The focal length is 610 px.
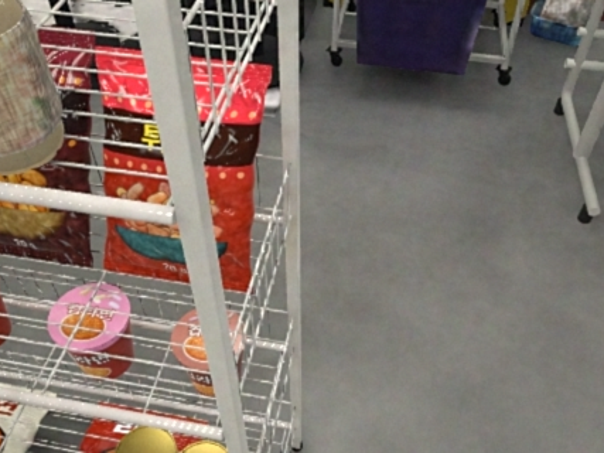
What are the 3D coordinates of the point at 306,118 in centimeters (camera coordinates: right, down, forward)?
(1.2, -31.2, 176.9)

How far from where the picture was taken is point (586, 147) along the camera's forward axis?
1523mm

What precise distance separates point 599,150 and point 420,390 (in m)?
0.92

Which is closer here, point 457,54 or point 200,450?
point 200,450

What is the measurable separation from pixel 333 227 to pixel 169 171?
1.19 meters

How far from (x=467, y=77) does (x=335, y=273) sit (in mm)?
888

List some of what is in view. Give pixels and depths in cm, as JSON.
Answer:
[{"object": "white wire rack", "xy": [156, 40], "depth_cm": 24.9}]

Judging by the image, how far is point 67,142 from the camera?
59.1cm

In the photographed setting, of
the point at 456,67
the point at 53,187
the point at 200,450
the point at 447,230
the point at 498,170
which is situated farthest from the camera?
the point at 456,67

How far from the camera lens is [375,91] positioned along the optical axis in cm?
185.7

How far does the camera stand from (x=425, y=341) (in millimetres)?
1268

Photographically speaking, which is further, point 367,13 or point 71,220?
point 367,13

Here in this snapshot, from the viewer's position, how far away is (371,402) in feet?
3.86

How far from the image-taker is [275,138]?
1.71 metres

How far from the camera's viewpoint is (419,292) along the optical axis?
135.3 centimetres

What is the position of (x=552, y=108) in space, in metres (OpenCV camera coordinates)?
(0.737, -0.348, 1.800)

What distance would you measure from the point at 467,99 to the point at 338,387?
3.364 ft

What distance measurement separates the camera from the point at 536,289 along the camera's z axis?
1.36 m
